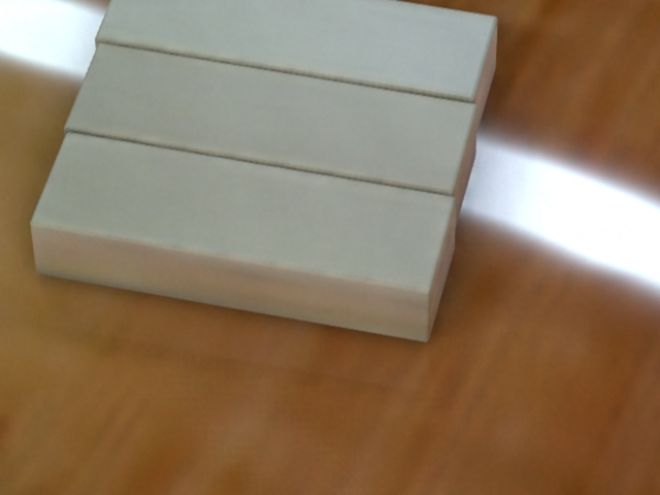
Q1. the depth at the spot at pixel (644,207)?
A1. I'd estimate 22.9 in.

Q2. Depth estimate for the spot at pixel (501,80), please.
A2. It's roughly 23.8 in from the lens.

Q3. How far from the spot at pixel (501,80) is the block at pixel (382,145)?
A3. I'd say 1.7 in.

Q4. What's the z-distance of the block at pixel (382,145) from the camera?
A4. 22.6 in from the camera.

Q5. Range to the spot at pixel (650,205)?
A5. That's 22.9 in.

